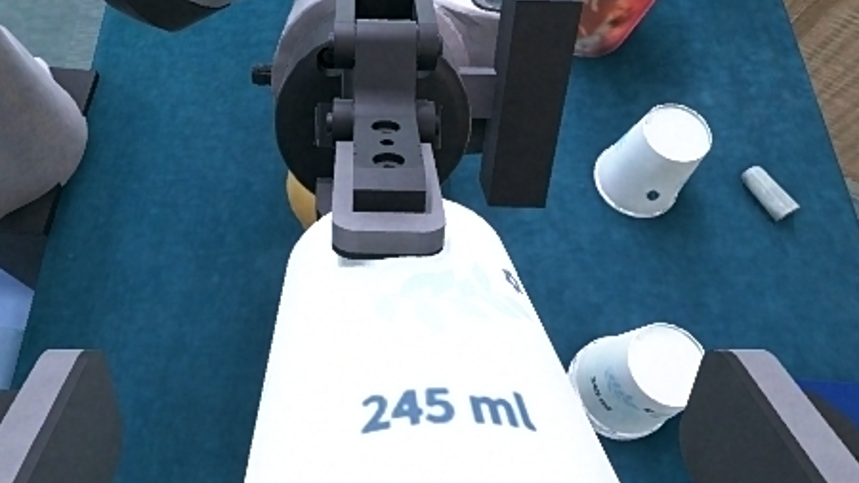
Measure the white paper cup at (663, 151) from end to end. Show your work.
Physical span ≈ 10.4 cm
Edges: (610, 205), (699, 116)
Apparent span = √((699 - 610)² + (205 - 116)²) = 126 px
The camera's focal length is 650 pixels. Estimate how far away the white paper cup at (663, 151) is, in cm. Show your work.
Depth = focal length · physical span / apparent span = 650 · 10.4 / 126 = 53.7 cm
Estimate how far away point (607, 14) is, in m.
0.589
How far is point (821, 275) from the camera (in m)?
0.557
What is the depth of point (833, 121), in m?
1.255
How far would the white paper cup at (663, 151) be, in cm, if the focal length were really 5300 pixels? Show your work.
Depth = focal length · physical span / apparent span = 5300 · 10.4 / 126 = 437.5 cm
